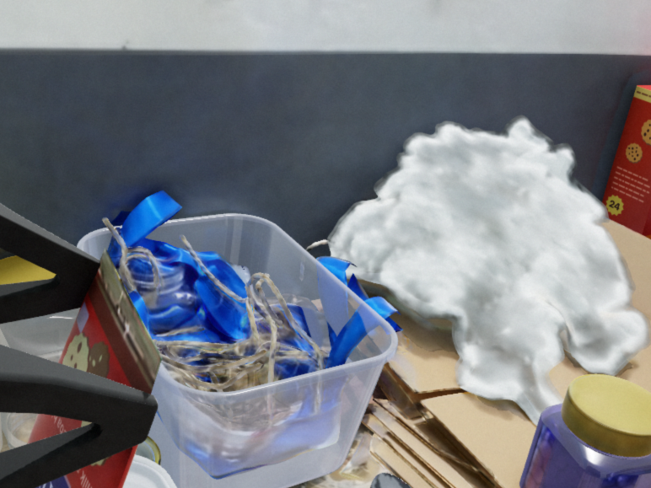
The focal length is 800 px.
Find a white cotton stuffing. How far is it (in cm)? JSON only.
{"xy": [559, 268], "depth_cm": 63.2}
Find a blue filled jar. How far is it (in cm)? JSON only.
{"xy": [572, 472], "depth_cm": 44.6}
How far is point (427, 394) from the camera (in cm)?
59.2
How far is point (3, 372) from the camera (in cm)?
17.6
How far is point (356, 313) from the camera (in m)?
0.525
